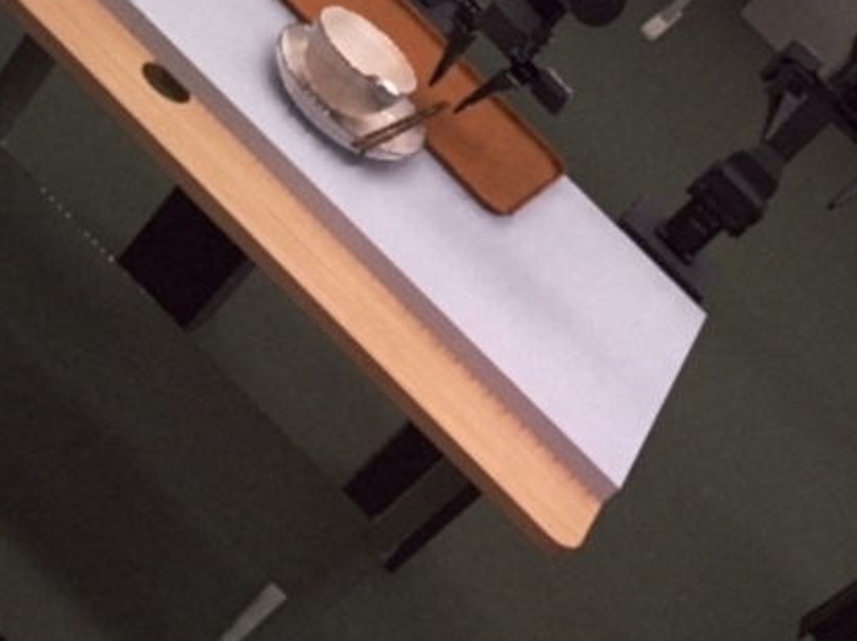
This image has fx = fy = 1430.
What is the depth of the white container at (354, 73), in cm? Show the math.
True span ≈ 10.5 cm
Endpoints: (310, 29), (389, 107)
Span in the image = √((389 − 310)² + (107 − 29)²) = 111 px
Distance = focal length × true span ÷ span in the image = 1430 × 10.5 ÷ 111 = 135.3 cm
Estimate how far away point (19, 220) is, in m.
1.48
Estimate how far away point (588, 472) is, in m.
1.30
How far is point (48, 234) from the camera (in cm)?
147.0
